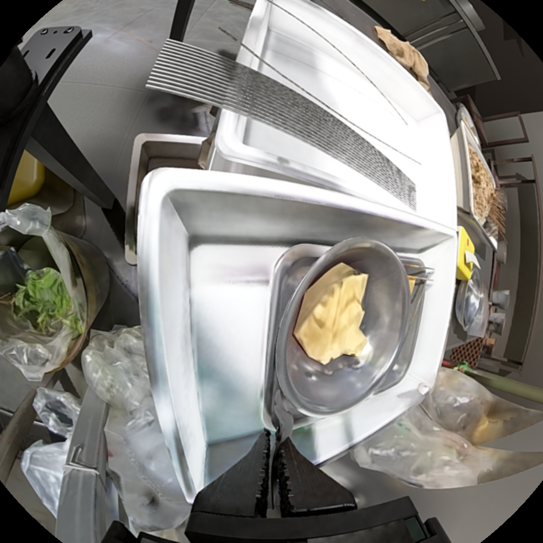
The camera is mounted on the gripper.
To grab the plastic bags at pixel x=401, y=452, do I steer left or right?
right

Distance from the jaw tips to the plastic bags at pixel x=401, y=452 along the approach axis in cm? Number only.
9

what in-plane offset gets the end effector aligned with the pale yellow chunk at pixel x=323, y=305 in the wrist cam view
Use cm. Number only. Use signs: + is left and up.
-5, 6

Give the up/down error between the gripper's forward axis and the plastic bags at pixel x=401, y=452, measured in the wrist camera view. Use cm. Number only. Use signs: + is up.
-15

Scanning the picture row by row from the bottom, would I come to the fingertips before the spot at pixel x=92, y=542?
no

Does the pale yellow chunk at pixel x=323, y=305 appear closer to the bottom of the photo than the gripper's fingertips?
no

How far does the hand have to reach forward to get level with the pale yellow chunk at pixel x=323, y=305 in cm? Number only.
9

